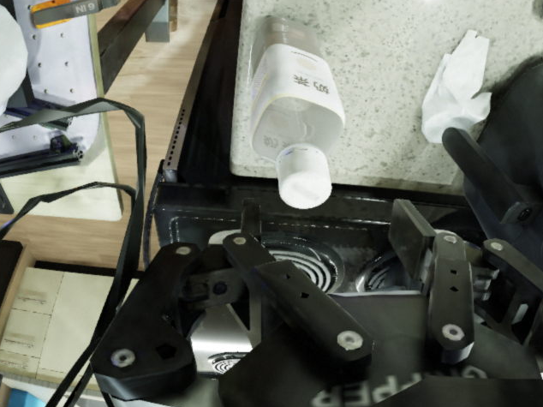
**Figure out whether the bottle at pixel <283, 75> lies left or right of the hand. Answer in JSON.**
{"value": "left"}

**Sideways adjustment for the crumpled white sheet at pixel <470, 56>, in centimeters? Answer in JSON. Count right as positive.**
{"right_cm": 20.6}

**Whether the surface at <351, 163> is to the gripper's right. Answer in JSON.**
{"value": true}

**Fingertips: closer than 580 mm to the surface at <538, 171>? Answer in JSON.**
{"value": true}

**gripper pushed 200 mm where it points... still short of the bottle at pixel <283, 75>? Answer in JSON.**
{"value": false}

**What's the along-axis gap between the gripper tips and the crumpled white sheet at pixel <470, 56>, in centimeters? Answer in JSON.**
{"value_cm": 22.2}

